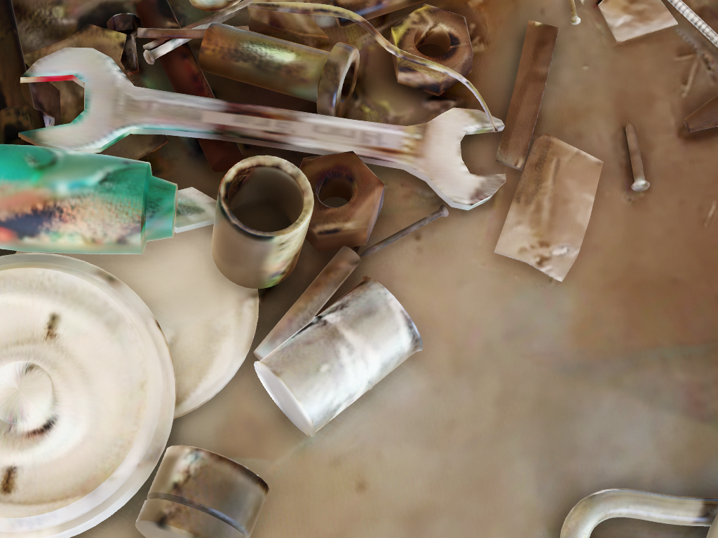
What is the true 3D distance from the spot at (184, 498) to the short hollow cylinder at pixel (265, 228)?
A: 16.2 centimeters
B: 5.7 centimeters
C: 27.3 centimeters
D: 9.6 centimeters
D

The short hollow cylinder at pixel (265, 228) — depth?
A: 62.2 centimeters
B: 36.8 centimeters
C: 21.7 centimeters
A

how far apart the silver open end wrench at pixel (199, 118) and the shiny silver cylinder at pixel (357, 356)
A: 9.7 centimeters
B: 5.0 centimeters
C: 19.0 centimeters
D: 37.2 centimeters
A

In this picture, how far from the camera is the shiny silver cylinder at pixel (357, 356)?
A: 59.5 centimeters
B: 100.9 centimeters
A

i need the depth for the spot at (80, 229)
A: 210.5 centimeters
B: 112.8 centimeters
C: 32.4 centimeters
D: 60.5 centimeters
D

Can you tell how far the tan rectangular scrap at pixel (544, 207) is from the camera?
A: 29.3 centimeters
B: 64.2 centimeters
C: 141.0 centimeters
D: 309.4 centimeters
B

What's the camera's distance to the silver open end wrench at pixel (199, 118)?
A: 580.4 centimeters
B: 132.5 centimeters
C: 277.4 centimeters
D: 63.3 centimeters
D

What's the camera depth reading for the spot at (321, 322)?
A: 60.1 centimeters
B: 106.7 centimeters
A

